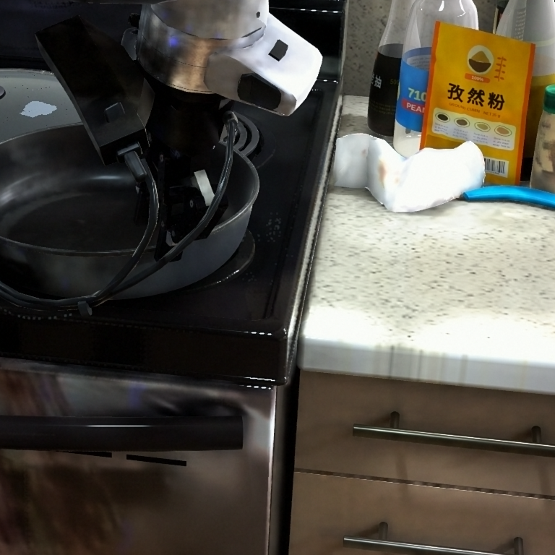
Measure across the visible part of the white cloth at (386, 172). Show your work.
Actual size ≈ 16.1 cm
Endpoints: (333, 169), (484, 179)
Size in the image = √((484 − 333)² + (179 − 169)²) = 151 px
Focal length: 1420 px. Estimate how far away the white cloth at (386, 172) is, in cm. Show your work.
Depth = focal length × actual size ÷ size in the image = 1420 × 16.1 ÷ 151 = 151.4 cm
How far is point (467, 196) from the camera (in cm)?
150.3
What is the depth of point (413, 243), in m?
1.418
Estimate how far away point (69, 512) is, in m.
1.254
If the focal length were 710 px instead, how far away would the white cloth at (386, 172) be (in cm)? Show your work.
Depth = focal length × actual size ÷ size in the image = 710 × 16.1 ÷ 151 = 75.7 cm
